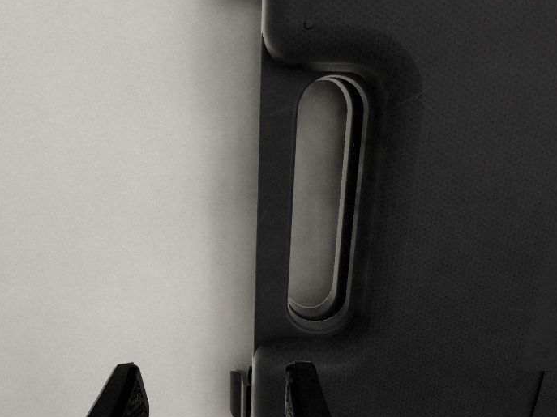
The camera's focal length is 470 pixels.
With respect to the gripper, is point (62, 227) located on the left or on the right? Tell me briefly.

Easy: left.

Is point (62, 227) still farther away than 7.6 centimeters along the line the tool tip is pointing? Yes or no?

Yes.

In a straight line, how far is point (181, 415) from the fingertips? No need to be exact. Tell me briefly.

14 centimeters, roughly.

